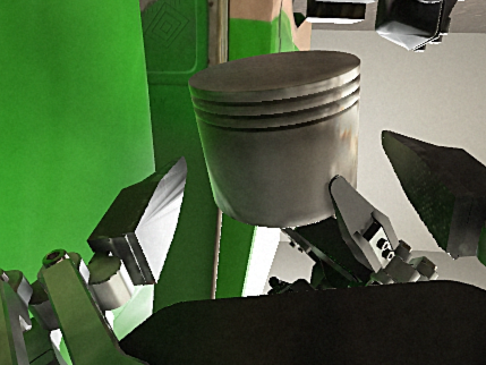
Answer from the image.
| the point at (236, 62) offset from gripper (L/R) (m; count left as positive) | 0.022 |
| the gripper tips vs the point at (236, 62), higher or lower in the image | lower |
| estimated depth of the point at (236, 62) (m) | 0.162 |
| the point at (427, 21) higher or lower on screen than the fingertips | higher |
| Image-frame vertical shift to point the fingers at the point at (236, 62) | up |
